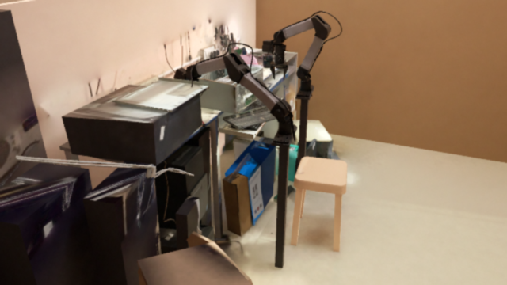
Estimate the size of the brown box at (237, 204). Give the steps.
Physical size ≈ 39.2 cm
Endpoints: (234, 171), (241, 236)
Apparent size = √((241 − 234)² + (236 − 171)²) = 65 px
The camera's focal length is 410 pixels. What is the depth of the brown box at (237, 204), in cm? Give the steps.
Depth = focal length × physical size ÷ apparent size = 410 × 39.2 ÷ 65 = 247.3 cm
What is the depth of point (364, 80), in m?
3.424
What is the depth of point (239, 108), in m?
2.137
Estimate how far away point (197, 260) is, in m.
1.480
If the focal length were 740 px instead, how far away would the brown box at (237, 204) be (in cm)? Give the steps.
Depth = focal length × physical size ÷ apparent size = 740 × 39.2 ÷ 65 = 446.3 cm
